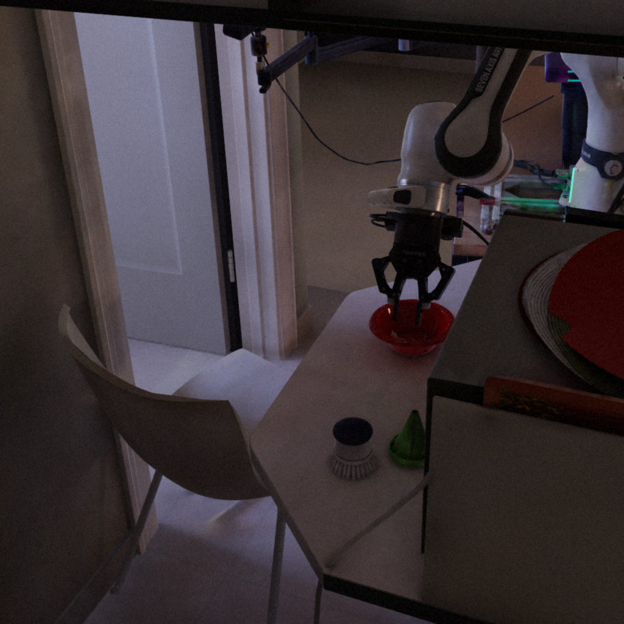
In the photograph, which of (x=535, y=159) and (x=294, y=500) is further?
(x=535, y=159)

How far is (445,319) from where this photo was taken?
1.60m

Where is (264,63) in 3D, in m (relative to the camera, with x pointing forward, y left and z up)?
(1.562, 0.082, 0.424)

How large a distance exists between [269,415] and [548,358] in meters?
0.55

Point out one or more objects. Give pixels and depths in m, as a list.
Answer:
- light grey placemat (538,300): 1.116 m
- scrub brush (349,432): 1.301 m

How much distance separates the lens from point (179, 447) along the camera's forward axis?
1494 millimetres

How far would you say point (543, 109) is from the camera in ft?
8.36

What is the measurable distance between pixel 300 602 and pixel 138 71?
1.43 metres

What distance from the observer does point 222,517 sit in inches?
89.50

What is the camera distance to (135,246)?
9.106ft

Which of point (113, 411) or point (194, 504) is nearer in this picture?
point (113, 411)

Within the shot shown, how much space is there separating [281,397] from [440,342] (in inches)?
11.12

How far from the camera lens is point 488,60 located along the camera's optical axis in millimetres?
1350

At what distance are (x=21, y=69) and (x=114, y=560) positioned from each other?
1122mm

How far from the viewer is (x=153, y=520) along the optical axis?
2216 mm

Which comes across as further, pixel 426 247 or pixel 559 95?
pixel 559 95

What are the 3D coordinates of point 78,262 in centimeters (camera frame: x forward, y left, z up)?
(177.0, 45.1, 9.5)

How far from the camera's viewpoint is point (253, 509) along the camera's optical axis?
7.517ft
